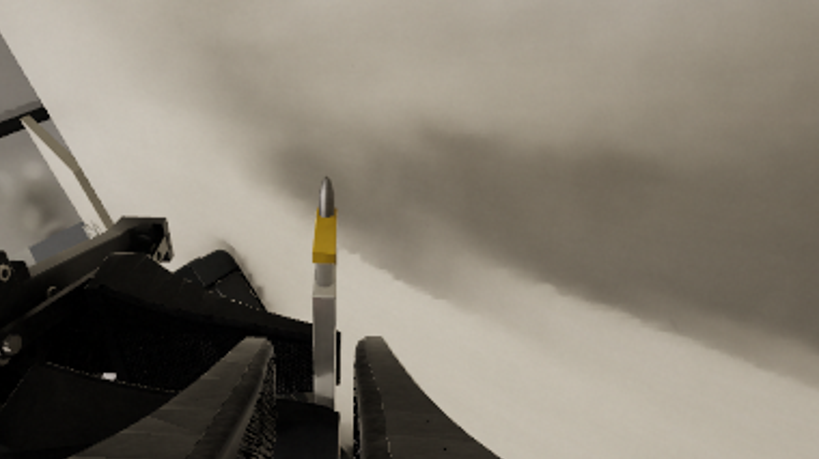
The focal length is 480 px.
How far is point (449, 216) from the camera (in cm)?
13.8
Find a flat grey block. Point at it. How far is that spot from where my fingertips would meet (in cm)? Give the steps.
Where the fingertips would meet: at (316, 376), depth ≈ 10.9 cm
Flat grey block: at (320, 326), depth ≈ 10.8 cm
Forward = object depth - fingertip depth = 10.8 - 10.9 = -0.1 cm
Right of the fingertips ≈ 0.1 cm
Down from the fingertips ≈ -1.1 cm
Straight-line distance = sqrt(forward^2 + right^2 + down^2) = sqrt((-0.1)^2 + 0.1^2 + (-1.1)^2) = 1.1 cm
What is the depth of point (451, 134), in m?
0.12
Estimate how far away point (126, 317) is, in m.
0.14
